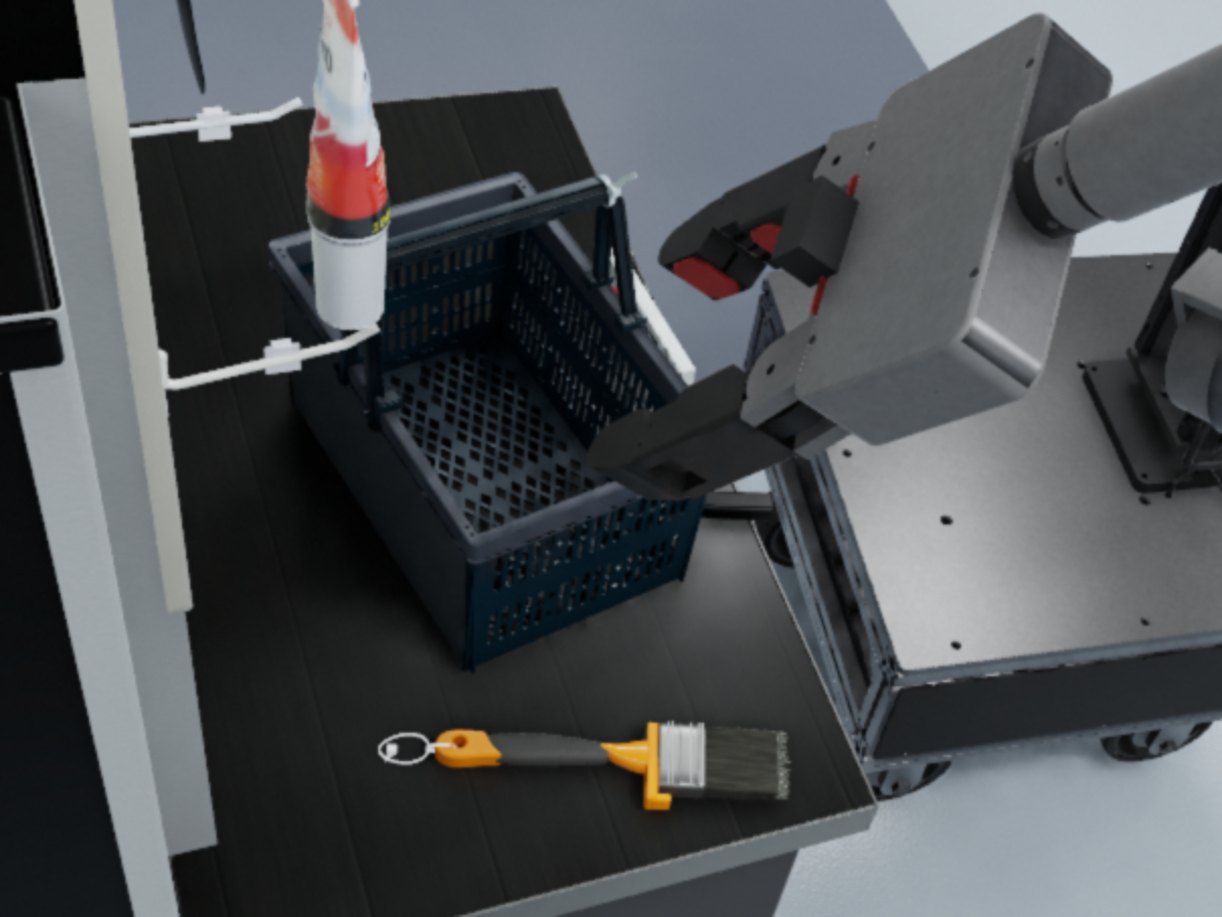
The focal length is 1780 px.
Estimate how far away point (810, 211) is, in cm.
80.3
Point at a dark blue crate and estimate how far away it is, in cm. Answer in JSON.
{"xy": [435, 537], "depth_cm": 115.2}
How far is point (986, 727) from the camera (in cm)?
175.1
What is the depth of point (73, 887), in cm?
84.2
